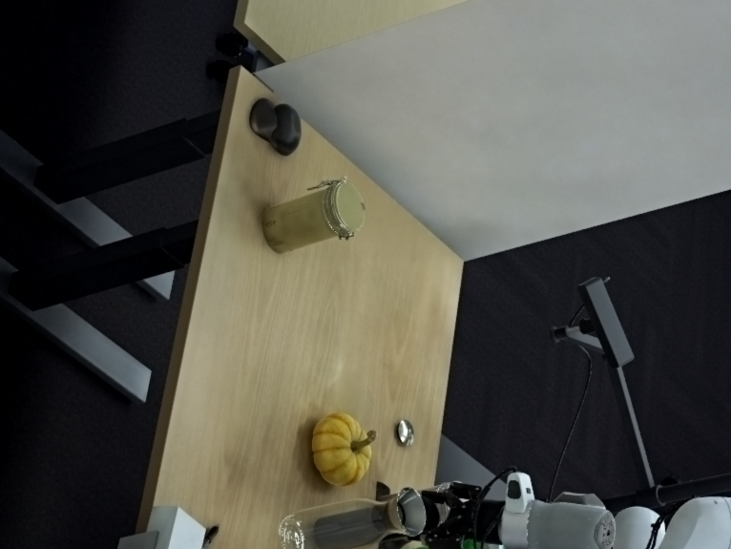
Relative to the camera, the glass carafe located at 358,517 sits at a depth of 4.28 m.
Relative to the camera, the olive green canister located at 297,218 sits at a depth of 4.49 m.
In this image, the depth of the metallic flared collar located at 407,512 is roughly 4.29 m.
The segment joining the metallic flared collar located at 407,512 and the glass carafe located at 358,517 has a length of 0.09 m.
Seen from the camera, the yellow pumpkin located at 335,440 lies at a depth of 4.47 m.
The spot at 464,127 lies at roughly 4.74 m from the camera.
